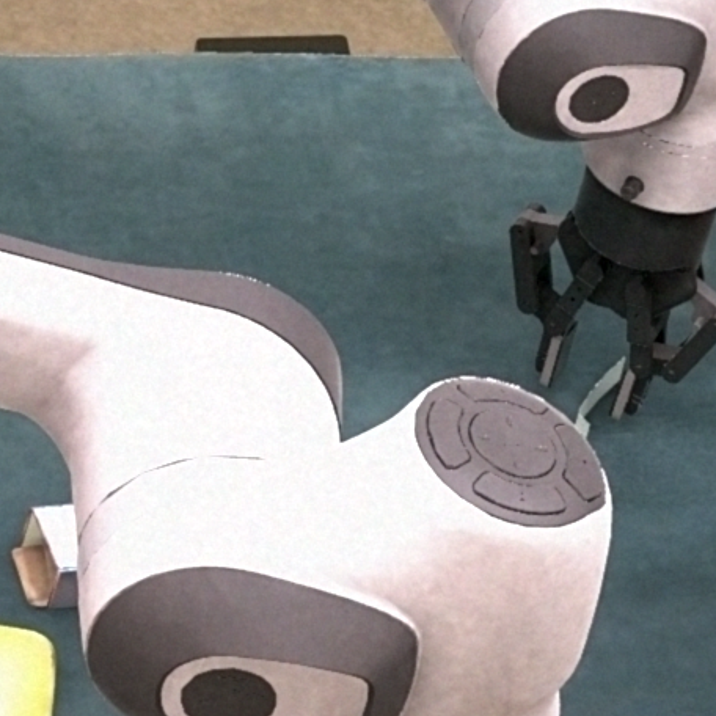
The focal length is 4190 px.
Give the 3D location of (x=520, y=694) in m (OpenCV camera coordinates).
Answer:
(0.056, 0.115, 1.435)

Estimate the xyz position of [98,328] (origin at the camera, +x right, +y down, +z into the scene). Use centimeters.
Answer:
(-9.1, -1.0, 146.3)

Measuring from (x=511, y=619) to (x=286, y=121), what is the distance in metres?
1.138

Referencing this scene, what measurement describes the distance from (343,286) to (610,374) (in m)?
0.164

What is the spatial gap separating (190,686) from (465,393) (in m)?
0.136

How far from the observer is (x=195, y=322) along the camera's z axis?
1467 mm

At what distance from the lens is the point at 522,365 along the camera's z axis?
2395mm

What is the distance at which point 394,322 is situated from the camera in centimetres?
240.3

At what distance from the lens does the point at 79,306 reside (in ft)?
4.782

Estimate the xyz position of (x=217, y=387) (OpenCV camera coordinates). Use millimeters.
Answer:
(-48, 10, 1445)

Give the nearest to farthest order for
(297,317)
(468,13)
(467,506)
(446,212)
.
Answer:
(467,506) → (297,317) → (468,13) → (446,212)

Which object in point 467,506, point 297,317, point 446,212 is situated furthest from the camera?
point 446,212

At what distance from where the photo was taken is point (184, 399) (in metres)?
1.441

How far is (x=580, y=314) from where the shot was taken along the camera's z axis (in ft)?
7.991

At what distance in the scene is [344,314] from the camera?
240.0cm

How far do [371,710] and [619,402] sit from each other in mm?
943

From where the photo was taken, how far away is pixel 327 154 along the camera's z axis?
2501 millimetres

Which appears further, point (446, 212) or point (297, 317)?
point (446, 212)

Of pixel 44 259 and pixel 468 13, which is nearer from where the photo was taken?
pixel 44 259

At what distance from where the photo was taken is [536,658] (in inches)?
56.08

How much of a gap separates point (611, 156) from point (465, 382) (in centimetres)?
79.8

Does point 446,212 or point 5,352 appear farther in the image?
point 446,212

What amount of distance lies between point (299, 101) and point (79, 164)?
0.155m
